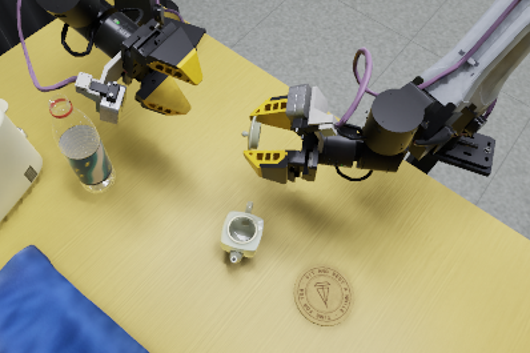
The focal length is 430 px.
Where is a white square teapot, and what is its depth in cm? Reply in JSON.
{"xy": [236, 232], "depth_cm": 73.8}
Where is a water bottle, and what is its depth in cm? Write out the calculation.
Location: (89, 171)
Opposite edges: (61, 152), (98, 134)
Size in the image = √((98 − 61)² + (152 − 134)²) = 41 px
Physical size ≈ 6.1 cm
Distance = focal length × physical size ÷ size in the image = 430 × 6.1 ÷ 41 = 64.0 cm
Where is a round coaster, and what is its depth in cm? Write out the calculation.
Location: (329, 293)
Opposite edges: (324, 263), (324, 326)
Size in the image = 326 − 263 = 63 px
Physical size ≈ 9.7 cm
Distance = focal length × physical size ÷ size in the image = 430 × 9.7 ÷ 63 = 66.2 cm
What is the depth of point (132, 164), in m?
0.805
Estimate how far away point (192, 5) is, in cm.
202.9
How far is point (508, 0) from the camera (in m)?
0.489
